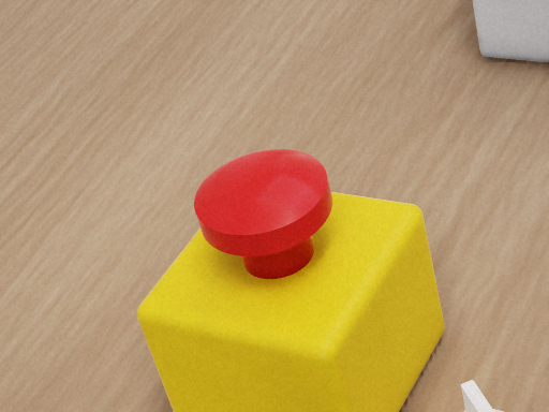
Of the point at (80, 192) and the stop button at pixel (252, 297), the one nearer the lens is the stop button at pixel (252, 297).
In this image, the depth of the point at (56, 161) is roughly 22.9 inches.
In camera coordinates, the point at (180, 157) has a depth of 22.2 inches.
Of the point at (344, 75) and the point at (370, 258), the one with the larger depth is the point at (344, 75).
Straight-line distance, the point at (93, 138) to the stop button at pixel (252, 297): 8.3 inches.
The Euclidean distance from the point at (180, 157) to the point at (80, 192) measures 1.7 inches.
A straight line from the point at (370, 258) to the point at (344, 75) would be 7.8 inches long.
